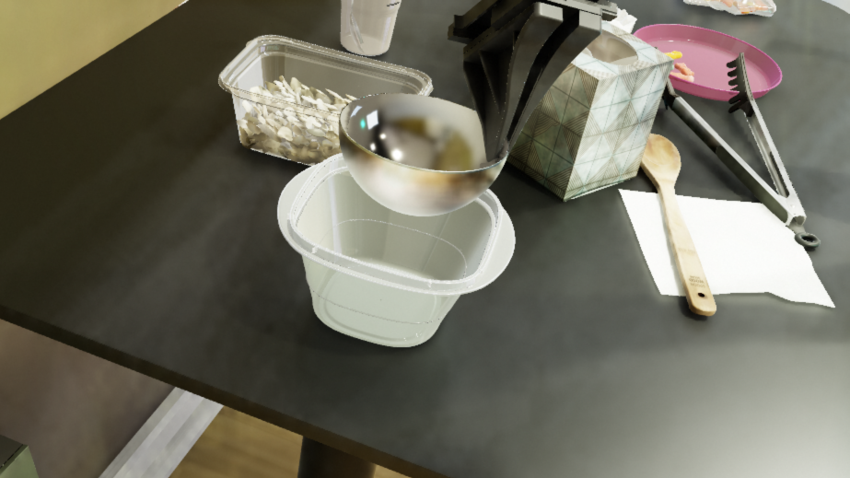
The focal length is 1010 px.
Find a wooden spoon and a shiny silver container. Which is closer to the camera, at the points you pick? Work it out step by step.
Wooden spoon: at (657, 158), depth ~ 105.9 cm
Shiny silver container: at (404, 134), depth ~ 78.1 cm
Compare the depths: 78.1 < 105.9
Closer: shiny silver container
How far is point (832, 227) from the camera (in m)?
1.008
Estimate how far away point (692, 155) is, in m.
1.091
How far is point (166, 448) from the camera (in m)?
1.587
